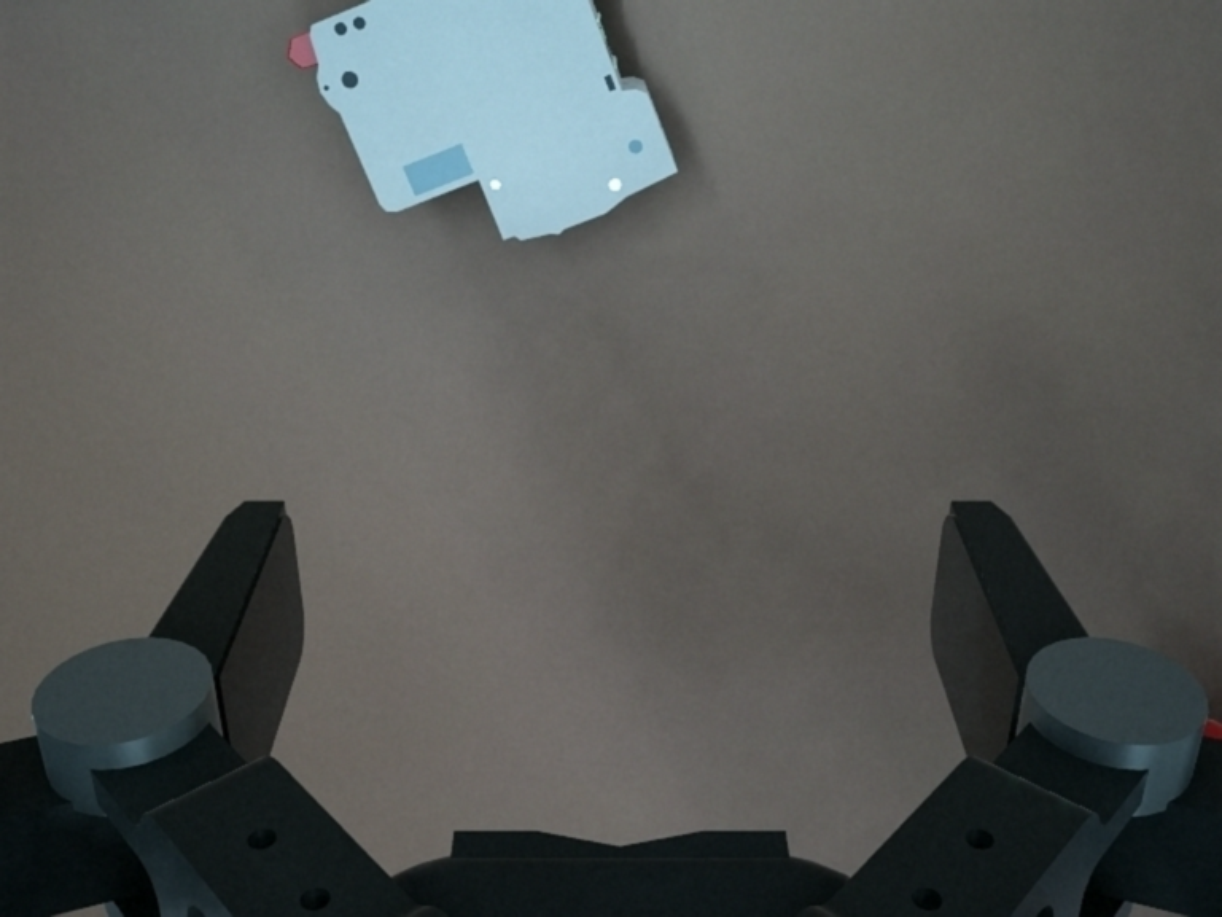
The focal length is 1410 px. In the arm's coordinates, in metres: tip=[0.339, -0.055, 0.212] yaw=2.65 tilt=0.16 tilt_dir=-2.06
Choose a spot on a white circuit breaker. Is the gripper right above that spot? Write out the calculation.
White circuit breaker: at (416, 75)
Where the gripper would land: (615, 263)
Offset right in the picture ≈ -0.045 m
Offset up in the picture ≈ 0.051 m
Picture right, in the arm's axes = (cos(yaw), sin(yaw)) = (cos(2.65), sin(2.65)) = (-0.882, 0.472)
Picture up, in the arm's axes = (-sin(yaw), cos(yaw)) = (-0.472, -0.882)
Move = offset right · picture right + offset up · picture up = -0.045 · (-0.882, 0.472) + 0.051 · (-0.472, -0.882) = (0.016, -0.066) m
Goal = tip + move = (0.339, -0.055) + (0.016, -0.066) = (0.355, -0.121) m
Length of the move = √(0.016² + (-0.066)²) = 0.068 m
Lined up (within 0.02 m)? 0.068 ≥ 0.02, so no
